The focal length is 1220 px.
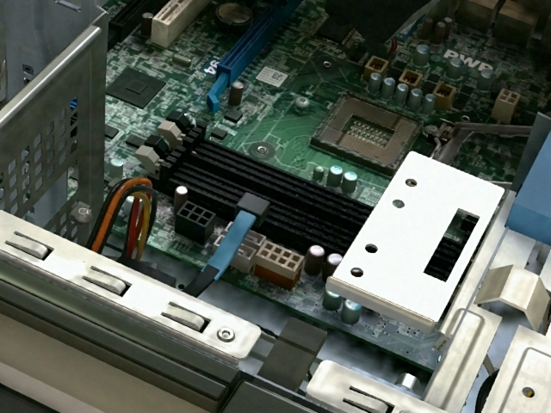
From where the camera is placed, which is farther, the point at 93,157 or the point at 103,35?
the point at 93,157

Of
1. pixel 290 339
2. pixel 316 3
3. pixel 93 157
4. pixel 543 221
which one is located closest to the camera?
pixel 290 339

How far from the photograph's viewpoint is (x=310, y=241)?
0.517 m

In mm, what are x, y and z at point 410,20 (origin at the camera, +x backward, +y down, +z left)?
(-402, -61, -44)

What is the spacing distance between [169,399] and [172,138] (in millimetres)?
282

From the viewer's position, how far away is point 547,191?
1.103 ft

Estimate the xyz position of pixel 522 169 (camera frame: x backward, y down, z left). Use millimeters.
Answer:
(-388, -12, -79)

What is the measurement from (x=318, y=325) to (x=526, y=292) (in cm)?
20.2

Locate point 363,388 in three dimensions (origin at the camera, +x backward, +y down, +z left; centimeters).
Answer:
(-28.2, 4.2, -2.0)

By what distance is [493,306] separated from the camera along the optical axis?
0.527 meters

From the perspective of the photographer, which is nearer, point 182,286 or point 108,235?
point 108,235

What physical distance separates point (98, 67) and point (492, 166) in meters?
0.228

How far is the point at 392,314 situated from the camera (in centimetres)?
31.1

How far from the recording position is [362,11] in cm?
39.7

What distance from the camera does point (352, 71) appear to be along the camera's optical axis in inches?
24.29

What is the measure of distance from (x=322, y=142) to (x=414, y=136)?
0.149 ft

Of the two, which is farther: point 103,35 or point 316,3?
point 316,3

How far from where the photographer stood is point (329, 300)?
49.8 cm

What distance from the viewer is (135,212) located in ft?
1.459

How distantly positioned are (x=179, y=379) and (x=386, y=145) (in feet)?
1.042

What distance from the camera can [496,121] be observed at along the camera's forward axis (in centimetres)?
60.2

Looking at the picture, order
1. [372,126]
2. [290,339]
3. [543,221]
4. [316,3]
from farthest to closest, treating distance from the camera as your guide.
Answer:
1. [316,3]
2. [372,126]
3. [543,221]
4. [290,339]

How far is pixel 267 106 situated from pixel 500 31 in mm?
144
